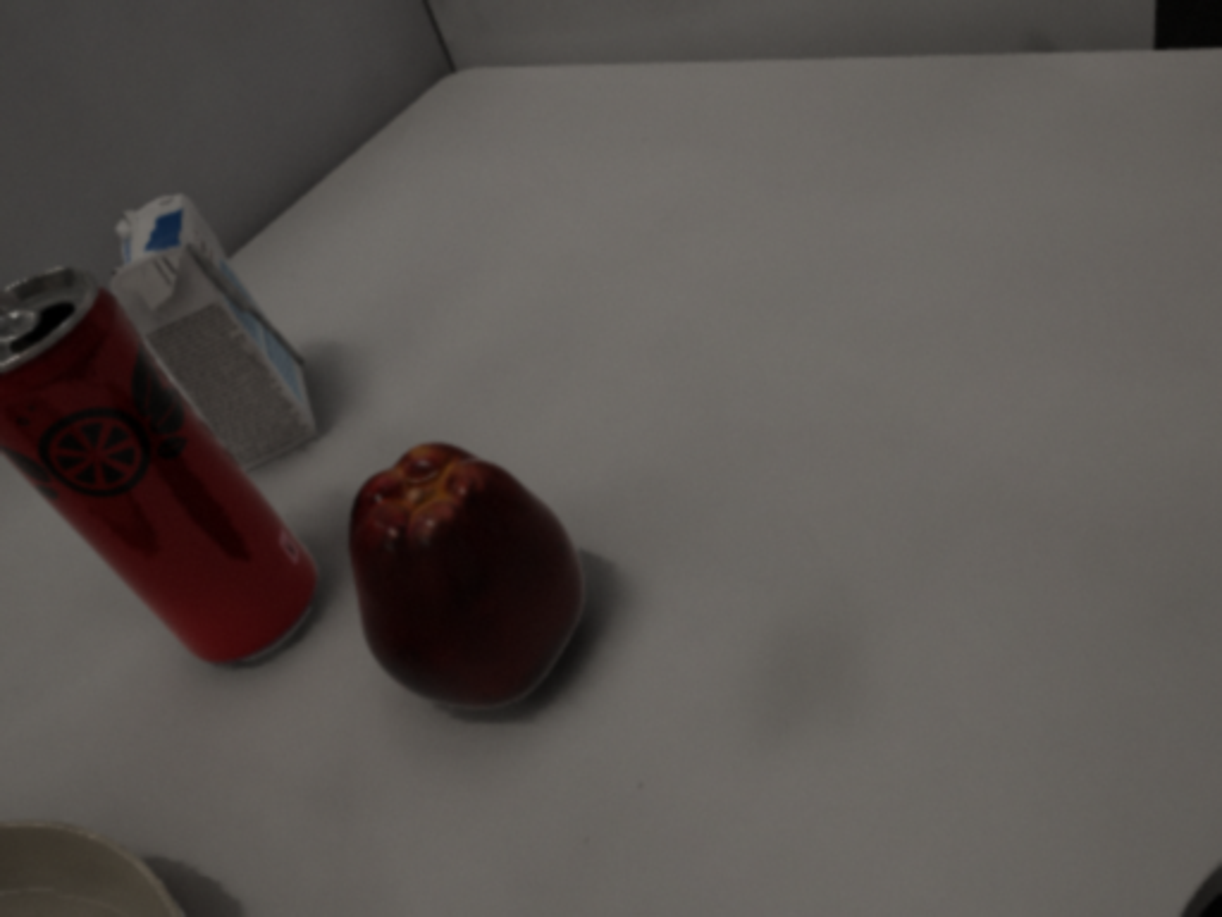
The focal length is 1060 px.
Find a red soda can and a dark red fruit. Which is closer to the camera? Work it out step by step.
Red soda can: pixel (206, 514), depth: about 35.5 cm
Dark red fruit: pixel (433, 524), depth: about 30.1 cm
Comparison: 30.1 < 35.5
Closer: dark red fruit
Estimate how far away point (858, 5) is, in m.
0.61
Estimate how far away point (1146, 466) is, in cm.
33.8
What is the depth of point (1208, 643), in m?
0.29
